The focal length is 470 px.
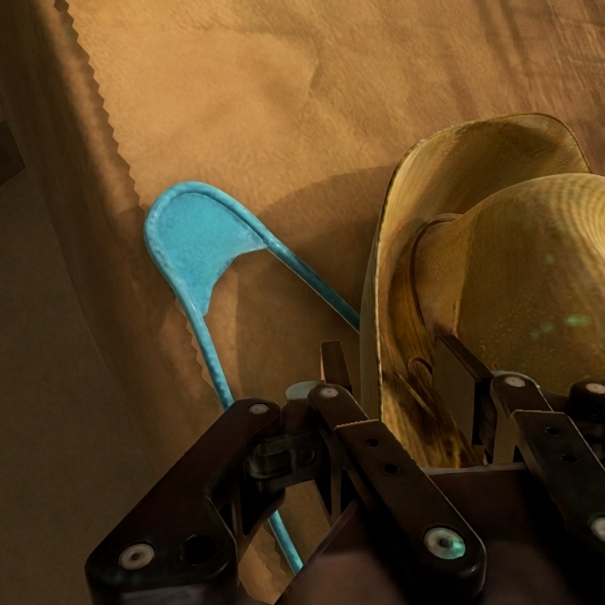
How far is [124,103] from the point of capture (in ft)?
0.774

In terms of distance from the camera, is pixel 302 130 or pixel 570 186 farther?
pixel 302 130

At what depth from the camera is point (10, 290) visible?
0.873 m

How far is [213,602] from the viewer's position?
0.073 metres

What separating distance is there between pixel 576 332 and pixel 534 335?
16mm

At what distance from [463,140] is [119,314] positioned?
20.4 cm

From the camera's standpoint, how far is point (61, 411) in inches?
34.25

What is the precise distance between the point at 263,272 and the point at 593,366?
0.155m

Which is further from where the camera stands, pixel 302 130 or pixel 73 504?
pixel 73 504

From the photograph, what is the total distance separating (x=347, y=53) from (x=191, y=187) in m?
0.177

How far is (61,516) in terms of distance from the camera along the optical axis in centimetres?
83.5

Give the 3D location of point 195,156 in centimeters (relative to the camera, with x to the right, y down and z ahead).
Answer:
(-5.6, -7.6, 24.7)

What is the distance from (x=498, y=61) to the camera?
400 mm

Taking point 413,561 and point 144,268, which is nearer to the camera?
point 413,561

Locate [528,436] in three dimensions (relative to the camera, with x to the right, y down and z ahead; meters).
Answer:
(0.045, 0.027, 0.095)

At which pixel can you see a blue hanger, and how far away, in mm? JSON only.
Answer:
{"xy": [203, 228], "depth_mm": 209}

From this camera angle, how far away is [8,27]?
0.916ft

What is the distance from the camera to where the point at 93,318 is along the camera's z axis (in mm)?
282
